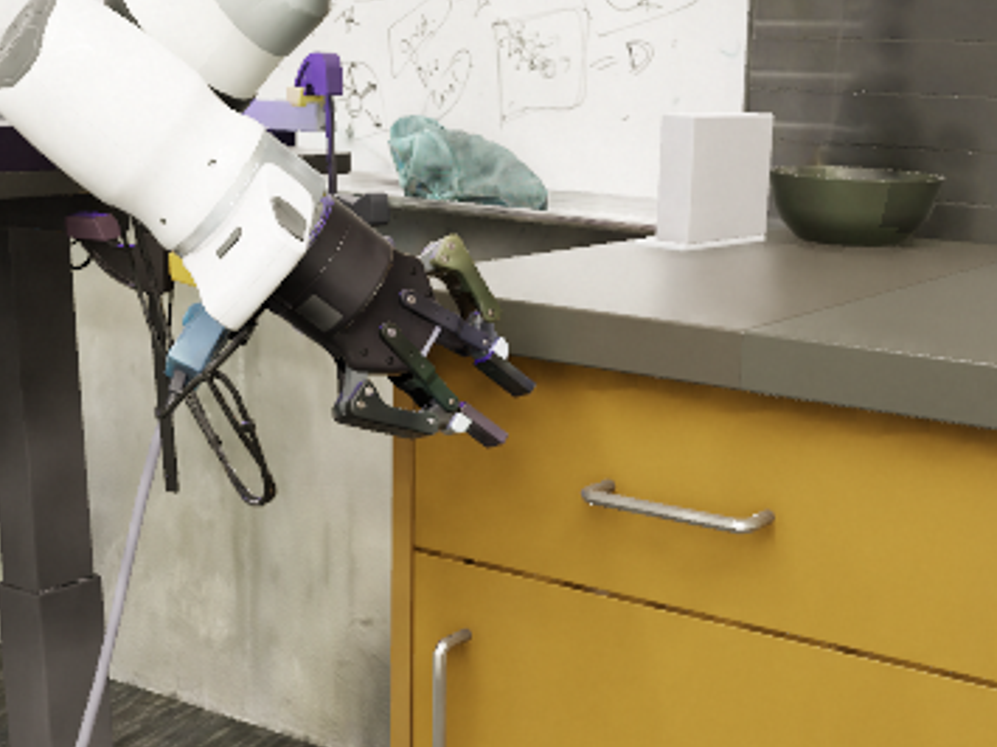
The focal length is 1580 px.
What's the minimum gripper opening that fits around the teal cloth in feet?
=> 0.3 feet
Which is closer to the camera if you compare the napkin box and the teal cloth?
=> the napkin box
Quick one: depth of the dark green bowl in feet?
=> 4.6 feet
